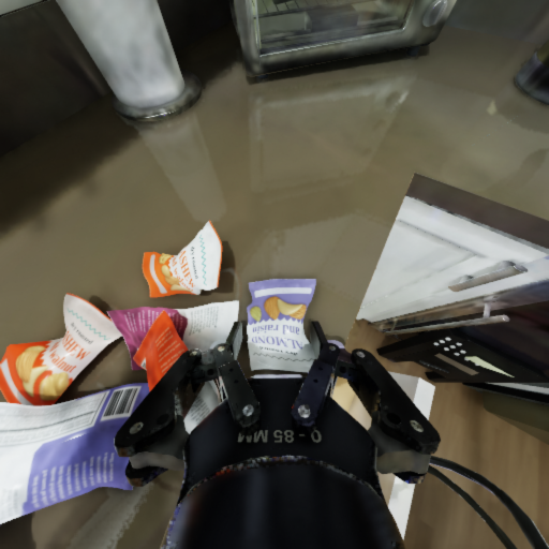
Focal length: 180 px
Q1. Estimate, in the real 3D scene, the distance from the purple white sachet @ (282,301) to the paper towel roll @ (125,52). Answer in a sentence.
A1. As the crow flies, the purple white sachet @ (282,301) to the paper towel roll @ (125,52) is 428 millimeters.

Q2. Distance of pixel (197,128) relative to pixel (355,353)? Answer in a sentence.
A2. Pixel (355,353) and pixel (197,128) sit about 428 millimeters from each other.

Q3. what depth is the paper towel roll @ (125,52) at
Answer in a sentence.
A3. From where the picture was taken, the paper towel roll @ (125,52) is about 262 millimeters away.

Q4. Guess how far pixel (355,353) is from the lens. Answer in a sentence.
A4. Looking through the camera, pixel (355,353) is about 125 millimeters away.

Q5. Find out if the purple white sachet @ (282,301) is farther than 130 millimeters from the camera
A5. Yes

Q6. How far does pixel (78,160) lie from the point of view of this shot? Answer in a sentence.
A6. Relative to the camera, pixel (78,160) sits at a depth of 294 millimeters.

Q7. Next, the distance between pixel (505,160) and pixel (78,160). Answer in a sentence.
A7. Going straight from pixel (505,160) to pixel (78,160) covers 705 millimeters.

